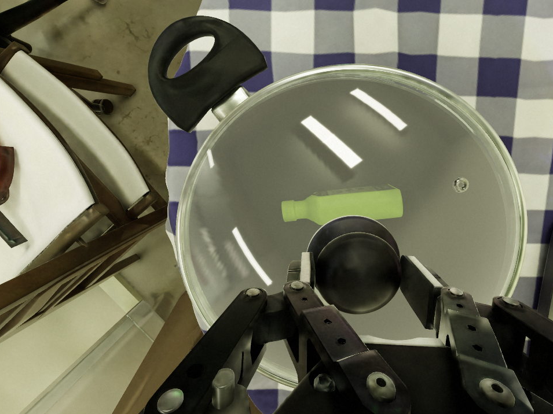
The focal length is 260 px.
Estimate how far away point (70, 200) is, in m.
0.448
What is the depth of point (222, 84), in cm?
18.1
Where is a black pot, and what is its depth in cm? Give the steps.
Location: (241, 59)
Opposite edges: (158, 105), (242, 32)
Size in pixels = sqrt((242 - 158)^2 + (105 - 32)^2) = 111 px
Real size: about 7.7 cm
Distance = focal length * real size / size in pixels = 260 * 7.7 / 111 = 18.0 cm
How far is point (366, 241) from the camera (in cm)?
14.3
